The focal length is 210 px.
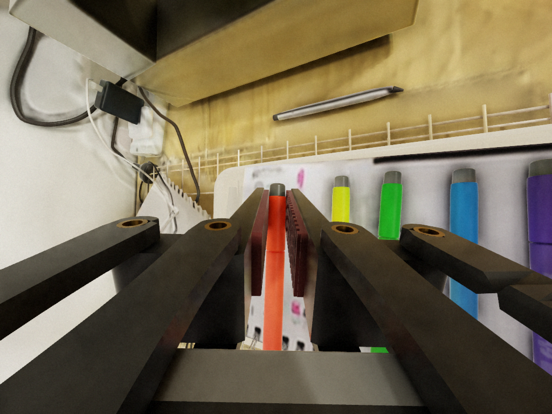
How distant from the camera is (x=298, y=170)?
0.548 feet

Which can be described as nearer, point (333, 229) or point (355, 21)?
point (333, 229)

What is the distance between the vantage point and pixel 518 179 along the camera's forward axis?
0.110 m

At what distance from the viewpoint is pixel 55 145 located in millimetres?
305

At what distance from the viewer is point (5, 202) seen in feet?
0.861

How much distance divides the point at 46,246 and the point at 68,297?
0.083 m

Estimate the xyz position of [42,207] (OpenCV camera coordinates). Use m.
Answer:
(-0.327, 0.000, 0.291)

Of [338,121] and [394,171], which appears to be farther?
[338,121]

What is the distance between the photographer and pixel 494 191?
0.114m

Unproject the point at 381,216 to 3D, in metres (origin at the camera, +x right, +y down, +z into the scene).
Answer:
(0.066, 0.006, 0.130)

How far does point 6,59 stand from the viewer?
0.266m

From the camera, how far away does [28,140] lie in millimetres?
281

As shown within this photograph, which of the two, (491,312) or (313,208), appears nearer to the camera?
(313,208)

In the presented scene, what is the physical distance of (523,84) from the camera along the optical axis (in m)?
0.174

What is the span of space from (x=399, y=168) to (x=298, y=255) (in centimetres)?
11.1

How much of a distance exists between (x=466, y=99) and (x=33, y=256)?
28.4 cm

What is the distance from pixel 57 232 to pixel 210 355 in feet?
1.381

